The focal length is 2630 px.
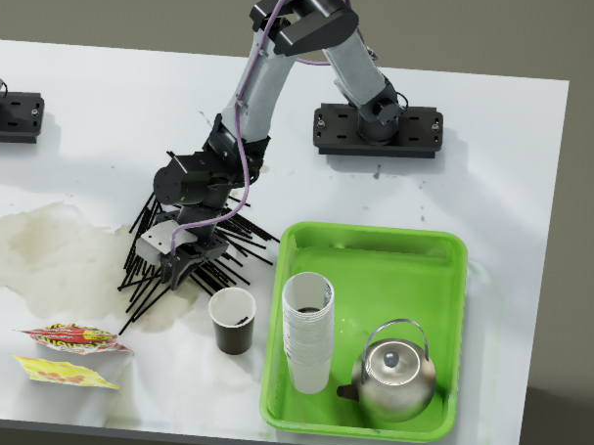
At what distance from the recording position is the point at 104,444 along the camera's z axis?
464.9 centimetres

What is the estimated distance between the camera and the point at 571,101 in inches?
199.91

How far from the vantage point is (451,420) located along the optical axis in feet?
12.338

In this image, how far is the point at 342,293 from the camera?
3935mm

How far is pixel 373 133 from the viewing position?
4.018m

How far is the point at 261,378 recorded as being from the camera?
12.502 feet

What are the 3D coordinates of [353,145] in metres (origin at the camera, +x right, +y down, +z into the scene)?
(0.087, -0.119, 4.038)

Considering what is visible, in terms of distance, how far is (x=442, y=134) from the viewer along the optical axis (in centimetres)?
404.5

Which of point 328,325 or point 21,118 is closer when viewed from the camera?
point 328,325

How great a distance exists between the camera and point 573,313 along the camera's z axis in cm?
479.6

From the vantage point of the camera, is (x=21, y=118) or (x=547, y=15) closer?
(x=21, y=118)

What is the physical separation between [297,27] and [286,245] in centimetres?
40.6

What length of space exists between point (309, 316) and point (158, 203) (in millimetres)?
463

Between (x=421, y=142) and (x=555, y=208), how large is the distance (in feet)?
3.104

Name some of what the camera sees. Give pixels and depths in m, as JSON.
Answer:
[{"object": "yellow snack bag", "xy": [54, 373], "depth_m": 3.762}, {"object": "paper cup", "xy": [232, 311], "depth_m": 3.885}, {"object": "steel kettle", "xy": [415, 395], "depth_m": 3.749}, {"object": "red snack bag", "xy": [81, 341], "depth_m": 3.772}]

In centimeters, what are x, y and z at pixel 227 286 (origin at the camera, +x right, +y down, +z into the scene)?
(-10.4, 9.5, 394.2)

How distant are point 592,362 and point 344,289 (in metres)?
0.931
